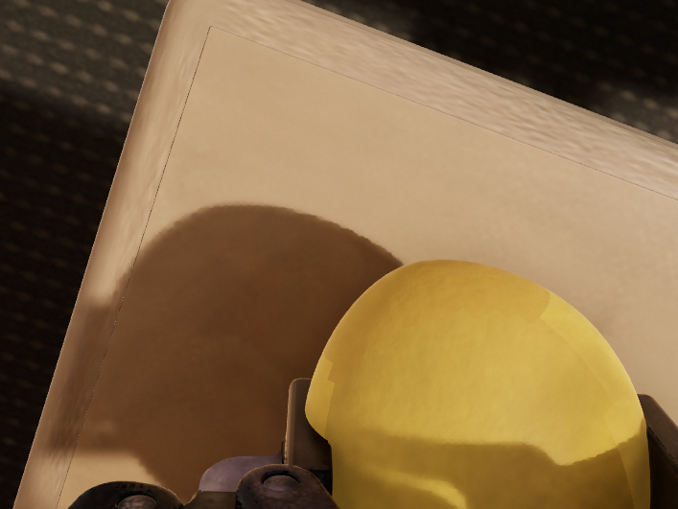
Operator: How far does the camera sit from the spot at (474, 427)?
Robot: around 5.0 in
Operator: what depth is the spot at (76, 335) at
Robot: around 7.5 in
Operator: what is distance of the spot at (667, 351) to the camera
Robot: around 7.7 in
Operator: What's the camera depth reading for the spot at (646, 303)?
Robot: around 7.6 in
